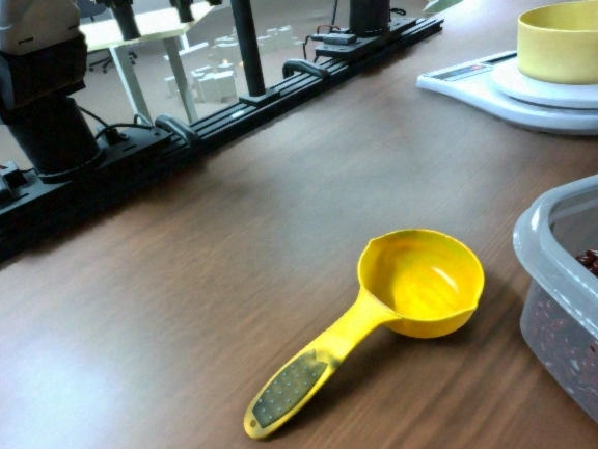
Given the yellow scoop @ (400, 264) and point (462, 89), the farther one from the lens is point (462, 89).
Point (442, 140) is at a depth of 36.2 cm.
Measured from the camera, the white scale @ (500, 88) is 36.3 cm away.
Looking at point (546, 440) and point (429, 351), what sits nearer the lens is point (546, 440).
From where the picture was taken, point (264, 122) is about 43.9 cm away.
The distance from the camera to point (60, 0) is 20.4 cm.
